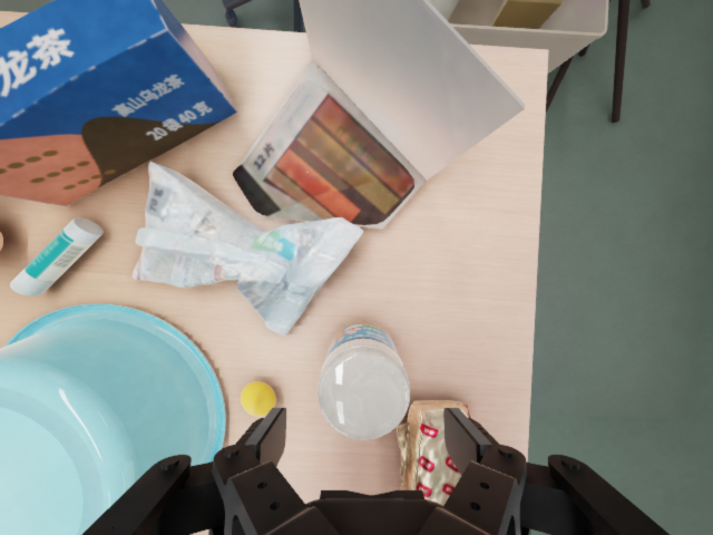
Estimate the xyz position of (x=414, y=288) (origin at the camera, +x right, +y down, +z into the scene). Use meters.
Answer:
(0.061, 0.021, 0.259)

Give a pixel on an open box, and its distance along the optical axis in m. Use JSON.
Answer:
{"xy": [392, 44], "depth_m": 0.144}

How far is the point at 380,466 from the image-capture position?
0.890 feet

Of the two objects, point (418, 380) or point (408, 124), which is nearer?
point (408, 124)

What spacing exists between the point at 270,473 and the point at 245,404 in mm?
193

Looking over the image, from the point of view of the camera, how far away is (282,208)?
0.247 metres

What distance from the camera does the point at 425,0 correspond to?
11.0cm

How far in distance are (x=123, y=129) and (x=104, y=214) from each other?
10.2cm

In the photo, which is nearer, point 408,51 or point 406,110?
point 408,51

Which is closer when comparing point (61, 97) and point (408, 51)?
point (408, 51)

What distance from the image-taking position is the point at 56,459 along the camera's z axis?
0.579 ft

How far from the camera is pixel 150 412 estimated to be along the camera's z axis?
0.208 metres

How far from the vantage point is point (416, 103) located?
0.168 meters

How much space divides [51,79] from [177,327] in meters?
0.209

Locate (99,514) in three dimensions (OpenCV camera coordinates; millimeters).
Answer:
(-186, 178, 180)

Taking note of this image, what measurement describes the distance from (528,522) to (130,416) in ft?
0.860

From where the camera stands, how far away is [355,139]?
0.243 meters

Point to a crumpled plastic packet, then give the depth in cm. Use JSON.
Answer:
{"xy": [286, 270], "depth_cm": 22.1}

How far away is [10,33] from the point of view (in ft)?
0.510

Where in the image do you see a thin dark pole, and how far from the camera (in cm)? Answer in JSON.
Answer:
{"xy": [616, 91], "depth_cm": 90.3}
